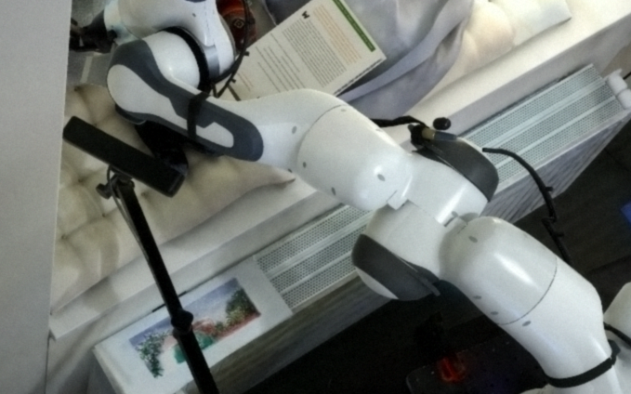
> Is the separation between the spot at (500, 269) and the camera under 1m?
no
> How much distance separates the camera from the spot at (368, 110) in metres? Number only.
2.35
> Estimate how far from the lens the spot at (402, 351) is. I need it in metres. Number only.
2.27
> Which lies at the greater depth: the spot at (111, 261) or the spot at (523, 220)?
spot at (523, 220)
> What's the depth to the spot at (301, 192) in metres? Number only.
2.34
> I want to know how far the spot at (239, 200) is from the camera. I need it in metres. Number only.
2.31
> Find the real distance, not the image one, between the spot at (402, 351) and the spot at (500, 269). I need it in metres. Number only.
0.51
